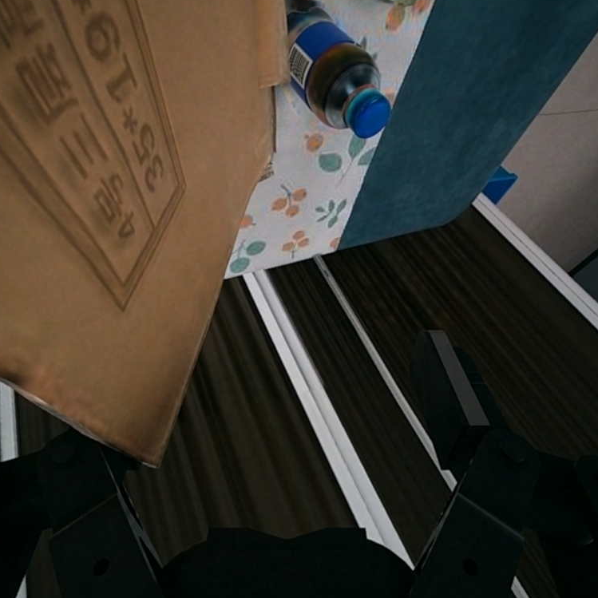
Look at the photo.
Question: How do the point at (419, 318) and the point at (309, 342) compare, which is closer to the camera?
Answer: The point at (309, 342) sits closer.

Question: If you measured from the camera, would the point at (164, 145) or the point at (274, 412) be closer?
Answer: That would be the point at (164, 145).

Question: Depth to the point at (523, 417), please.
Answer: About 868 millimeters.

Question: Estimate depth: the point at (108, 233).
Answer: Estimated at 69 millimeters.

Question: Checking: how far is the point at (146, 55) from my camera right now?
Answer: I'd estimate 73 millimeters.

